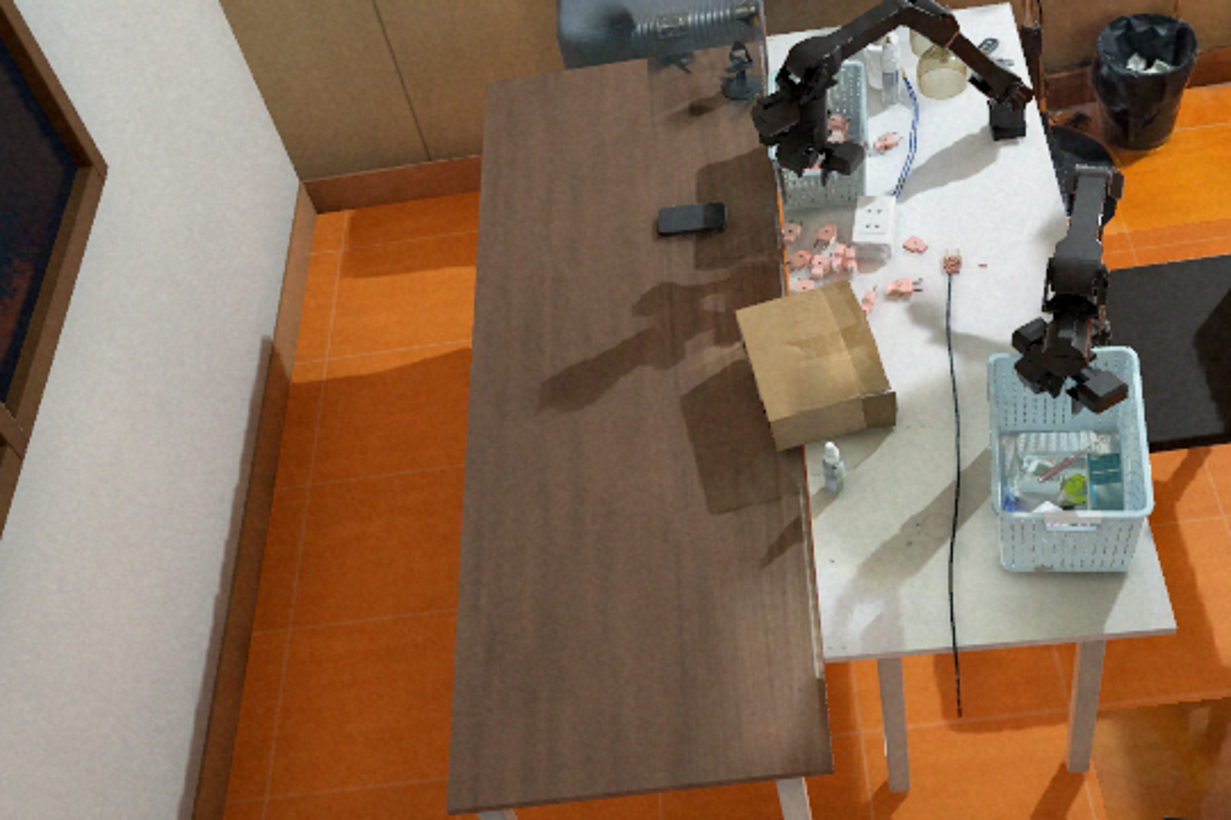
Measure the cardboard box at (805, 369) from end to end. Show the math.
True size ≈ 20.5 cm
Endpoints: (756, 384), (877, 349)
Size in pixels = √((877 - 756)² + (384 - 349)²) = 126 px
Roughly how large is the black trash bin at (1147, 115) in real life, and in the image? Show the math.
True size ≈ 33.2 cm
Endpoints: (1115, 145), (1159, 14)
Size in pixels = √((1159 - 1115)² + (145 - 14)²) = 138 px
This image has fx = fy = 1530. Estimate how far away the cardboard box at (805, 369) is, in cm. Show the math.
Distance = focal length × true size / size in pixels = 1530 × 20.5 / 126 = 248.9 cm
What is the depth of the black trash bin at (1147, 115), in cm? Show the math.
Distance = focal length × true size / size in pixels = 1530 × 33.2 / 138 = 368.1 cm
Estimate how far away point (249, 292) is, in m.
3.590
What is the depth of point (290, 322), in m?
3.824
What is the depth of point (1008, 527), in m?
2.179
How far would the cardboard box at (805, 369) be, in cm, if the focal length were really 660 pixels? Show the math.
Distance = focal length × true size / size in pixels = 660 × 20.5 / 126 = 107.4 cm
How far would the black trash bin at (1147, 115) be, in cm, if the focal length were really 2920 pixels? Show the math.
Distance = focal length × true size / size in pixels = 2920 × 33.2 / 138 = 702.5 cm
